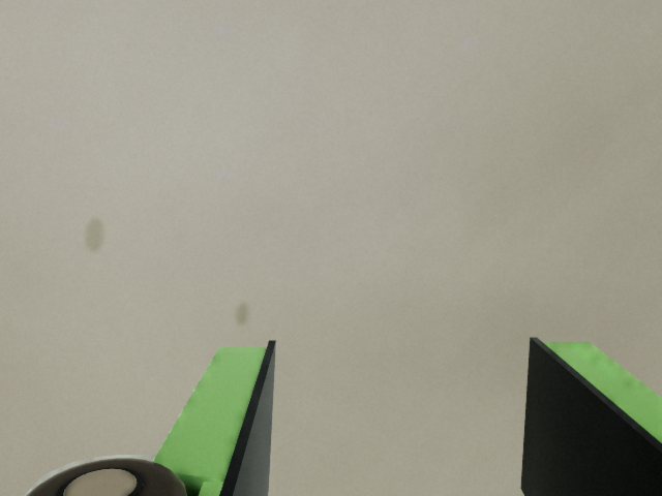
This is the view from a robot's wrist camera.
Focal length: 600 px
Say the depth of the spot at pixel (x=577, y=181).
[A] 83.8 cm [B] 21.4 cm [C] 42.3 cm
-> B
Say the depth of the spot at pixel (x=365, y=52).
[A] 20.8 cm [B] 10.4 cm [C] 5.2 cm
-> A
Say the depth of the spot at pixel (x=362, y=243).
[A] 14.2 cm [B] 21.7 cm
-> B
Say the depth of the spot at pixel (x=204, y=45).
[A] 32.3 cm [B] 77.7 cm [C] 20.8 cm [D] 50.1 cm
-> C
Say the depth of the spot at pixel (x=522, y=262).
[A] 11.0 cm [B] 21.8 cm
-> B
Say the depth of the spot at pixel (x=320, y=395).
[A] 61.5 cm [B] 37.2 cm [C] 101.7 cm [D] 22.5 cm
-> D
What's the distance from my viewpoint to the spot at pixel (x=23, y=329)?
[A] 35.9 cm [B] 22.2 cm [C] 13.7 cm
-> B
